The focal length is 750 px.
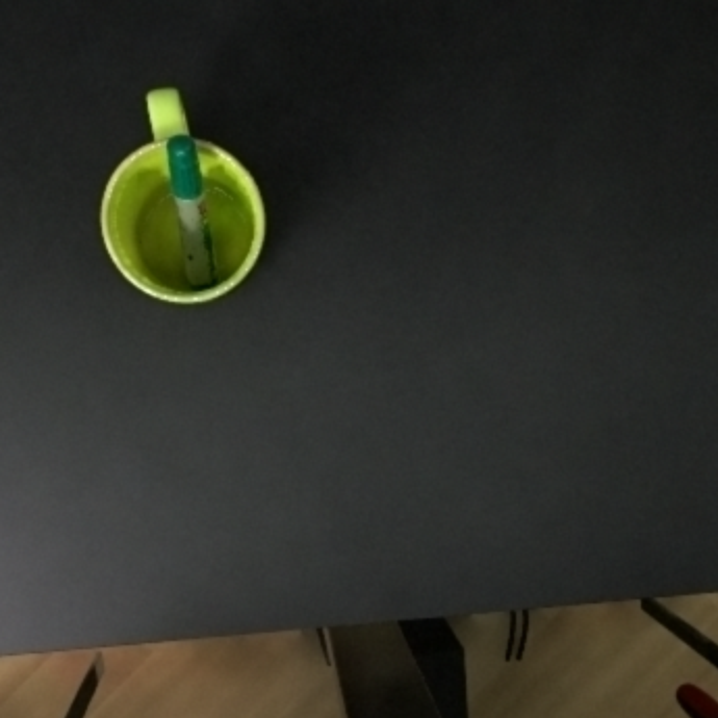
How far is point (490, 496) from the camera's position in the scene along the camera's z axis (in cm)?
53.5

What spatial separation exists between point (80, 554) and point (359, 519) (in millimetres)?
191

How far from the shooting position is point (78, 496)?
1.628 ft

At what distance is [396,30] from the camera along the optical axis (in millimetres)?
507

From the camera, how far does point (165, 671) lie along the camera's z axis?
1.261 metres

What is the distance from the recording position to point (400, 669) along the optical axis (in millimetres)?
755

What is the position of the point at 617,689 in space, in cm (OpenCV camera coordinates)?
(48.3, 62.3, 137.8)

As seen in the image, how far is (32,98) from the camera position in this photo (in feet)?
1.570

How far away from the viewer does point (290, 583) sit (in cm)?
51.9

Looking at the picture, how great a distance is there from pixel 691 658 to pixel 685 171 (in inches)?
46.23

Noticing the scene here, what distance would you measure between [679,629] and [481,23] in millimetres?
517

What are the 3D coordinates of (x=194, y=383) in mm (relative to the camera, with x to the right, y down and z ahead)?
(-110, 18, 502)

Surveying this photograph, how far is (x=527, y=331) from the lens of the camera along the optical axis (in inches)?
20.94

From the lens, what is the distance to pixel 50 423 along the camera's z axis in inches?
19.33

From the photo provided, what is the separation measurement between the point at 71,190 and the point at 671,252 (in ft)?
1.355

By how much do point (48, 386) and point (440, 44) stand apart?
344 mm

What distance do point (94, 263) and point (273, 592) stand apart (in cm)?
25.3

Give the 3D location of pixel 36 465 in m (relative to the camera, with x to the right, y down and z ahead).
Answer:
(-0.213, 0.072, 0.491)
